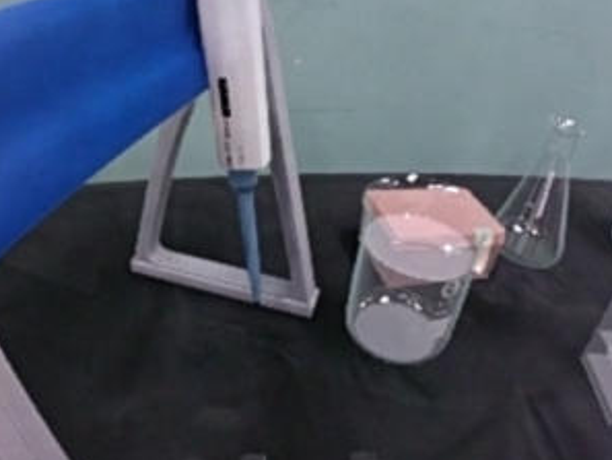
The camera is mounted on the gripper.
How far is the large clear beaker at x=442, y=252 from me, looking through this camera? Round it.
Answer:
approx. 0.34 m
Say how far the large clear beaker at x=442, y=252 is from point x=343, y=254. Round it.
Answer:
approx. 0.18 m
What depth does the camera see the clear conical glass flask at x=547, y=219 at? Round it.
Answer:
approx. 0.50 m
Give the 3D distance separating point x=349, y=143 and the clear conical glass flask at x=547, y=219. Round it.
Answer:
approx. 0.50 m
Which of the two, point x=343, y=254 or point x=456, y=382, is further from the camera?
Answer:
point x=343, y=254
